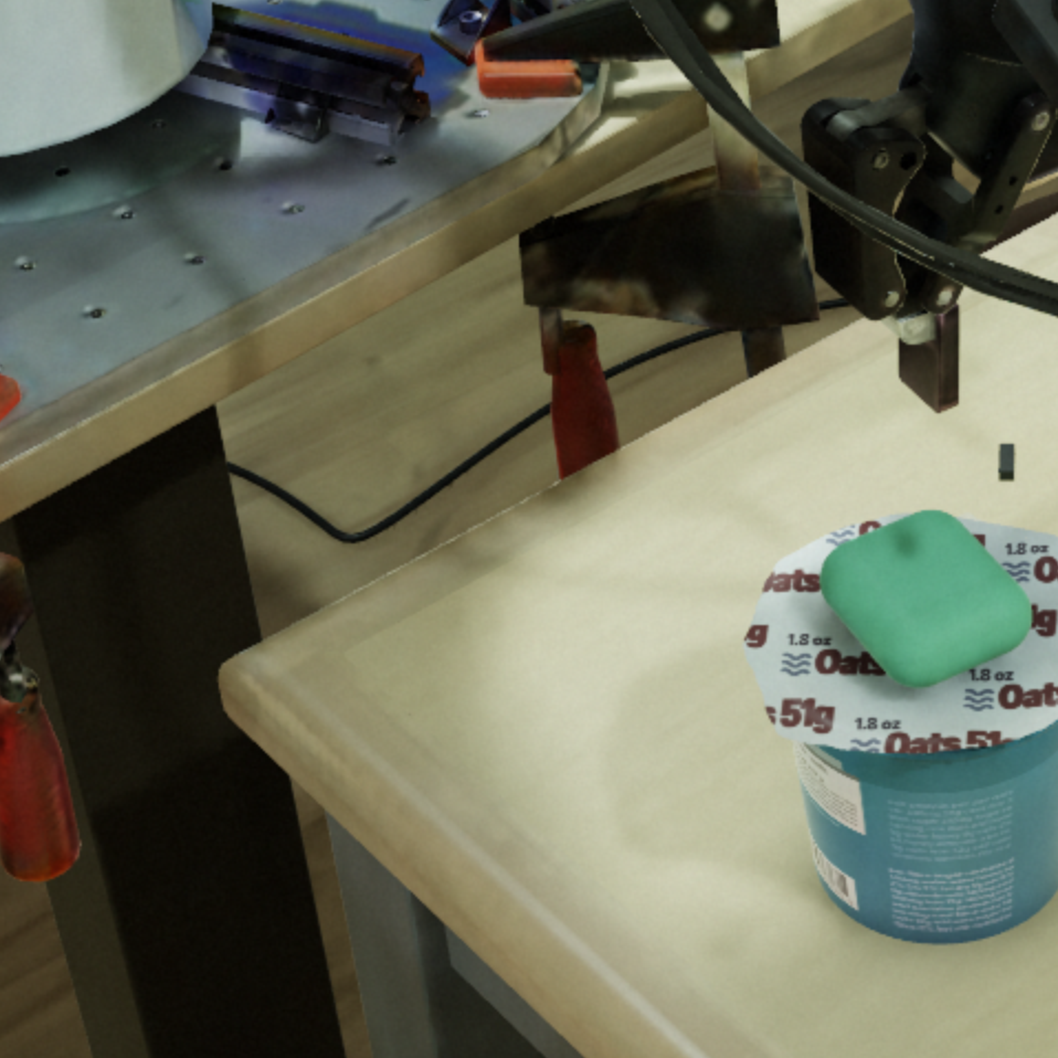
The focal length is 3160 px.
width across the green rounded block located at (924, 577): 4.2 cm
